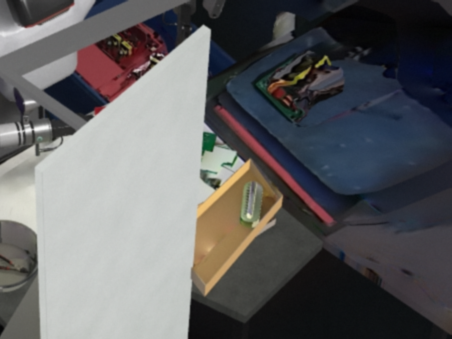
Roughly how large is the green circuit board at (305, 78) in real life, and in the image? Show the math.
Real size ≈ 18.4 cm
Endpoints: (270, 104), (329, 62)
Size in pixels = √((329 − 270)² + (104 − 62)²) = 72 px
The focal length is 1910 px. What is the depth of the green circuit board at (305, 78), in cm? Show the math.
Depth = focal length × real size ÷ size in pixels = 1910 × 18.4 ÷ 72 = 488.1 cm
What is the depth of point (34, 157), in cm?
470.0
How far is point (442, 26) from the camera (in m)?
5.03
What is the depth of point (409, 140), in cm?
475.8
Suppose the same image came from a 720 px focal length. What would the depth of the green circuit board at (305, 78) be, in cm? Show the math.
Depth = focal length × real size ÷ size in pixels = 720 × 18.4 ÷ 72 = 184.0 cm
